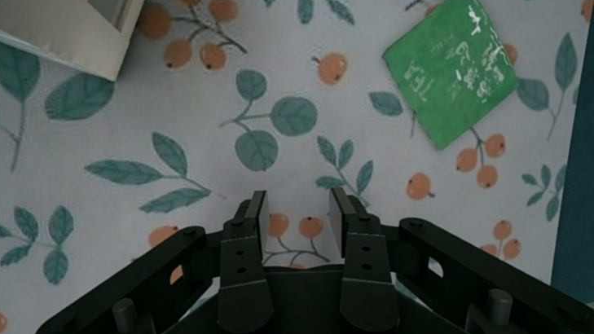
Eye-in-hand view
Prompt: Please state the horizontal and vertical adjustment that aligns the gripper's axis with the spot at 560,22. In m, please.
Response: To center the spot at 560,22 on the tool axis, the gripper moves 0.226 metres to the right and 0.116 metres up.

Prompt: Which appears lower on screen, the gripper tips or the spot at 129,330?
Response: The spot at 129,330 is lower in the picture.

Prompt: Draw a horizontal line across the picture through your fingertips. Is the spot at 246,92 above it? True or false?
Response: True.

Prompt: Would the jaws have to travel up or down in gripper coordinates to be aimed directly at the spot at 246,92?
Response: In the gripper's own frame, pointing straight at the spot at 246,92 requires the gripper to move up.

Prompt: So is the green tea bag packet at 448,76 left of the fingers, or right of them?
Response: Right!

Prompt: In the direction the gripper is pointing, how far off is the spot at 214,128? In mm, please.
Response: About 57 millimetres, forward only.

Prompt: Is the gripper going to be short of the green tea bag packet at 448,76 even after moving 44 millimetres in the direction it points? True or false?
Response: true

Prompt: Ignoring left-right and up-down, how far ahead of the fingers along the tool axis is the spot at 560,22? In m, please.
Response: Around 0.139 metres to go.

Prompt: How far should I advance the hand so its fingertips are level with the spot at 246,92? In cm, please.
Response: The spot at 246,92: 6.6 centimetres.

